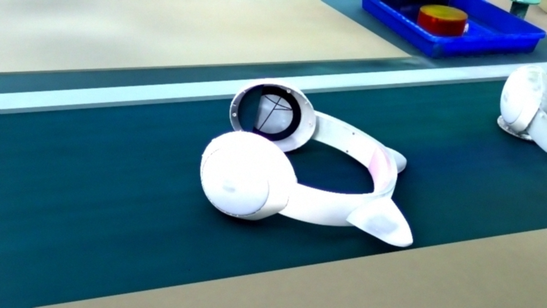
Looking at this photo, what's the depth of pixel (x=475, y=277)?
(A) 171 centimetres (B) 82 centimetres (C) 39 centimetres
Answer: (C)
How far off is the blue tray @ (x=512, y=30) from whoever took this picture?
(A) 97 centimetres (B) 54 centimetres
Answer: (A)
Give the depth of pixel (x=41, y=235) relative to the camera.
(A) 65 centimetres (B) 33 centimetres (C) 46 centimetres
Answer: (C)
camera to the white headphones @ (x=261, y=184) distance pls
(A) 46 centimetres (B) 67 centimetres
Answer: (A)
